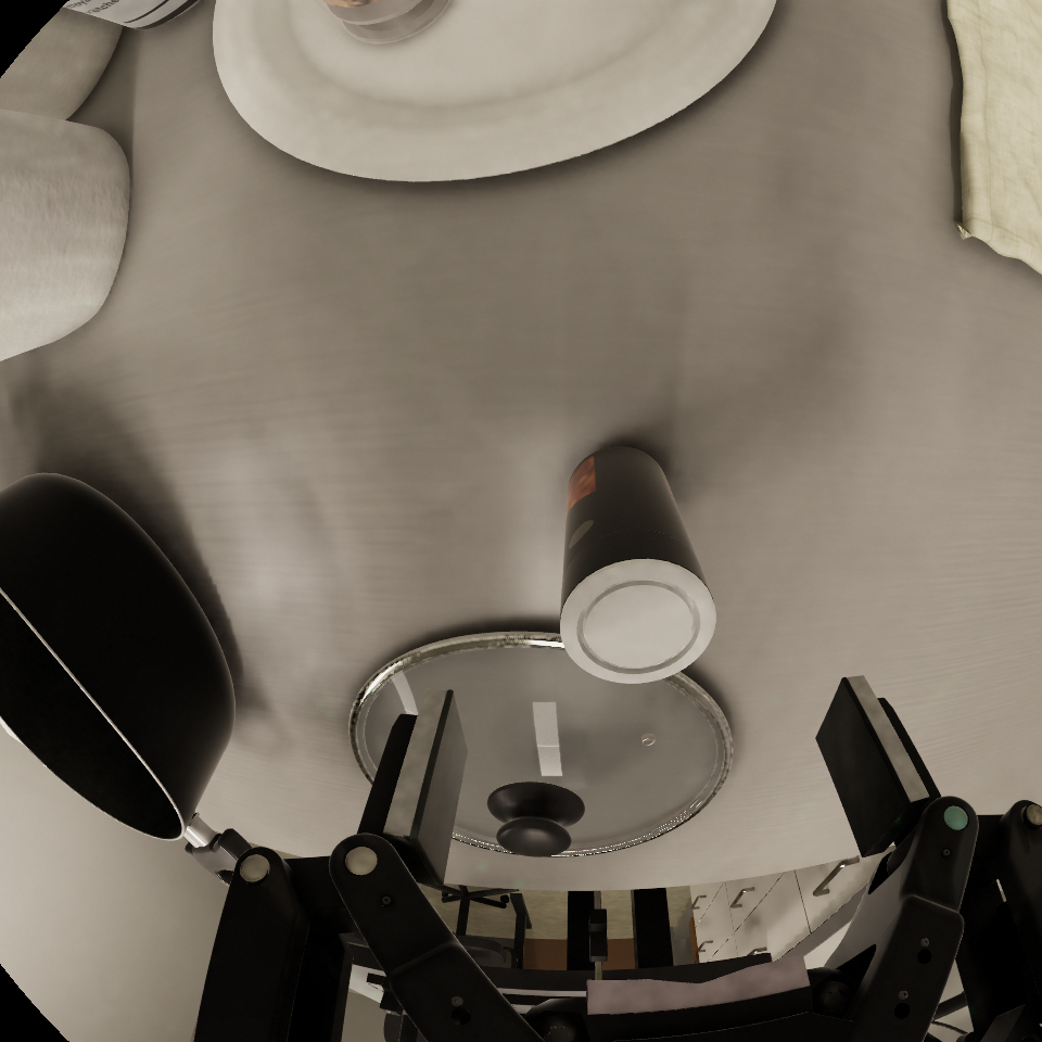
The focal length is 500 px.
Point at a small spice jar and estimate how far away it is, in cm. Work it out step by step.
Location: (635, 492)
Edge pixels: (565, 517), (673, 498)
Size in the image = √((673 − 565)² + (517 − 498)²) = 110 px
Real size ≈ 3.7 cm
Depth = focal length × real size ÷ size in the image = 500 × 3.7 ÷ 110 = 16.8 cm
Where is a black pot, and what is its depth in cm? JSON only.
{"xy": [85, 581], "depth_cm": 15.2}
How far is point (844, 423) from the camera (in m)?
0.191
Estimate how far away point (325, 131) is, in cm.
12.5
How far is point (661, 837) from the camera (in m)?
0.344
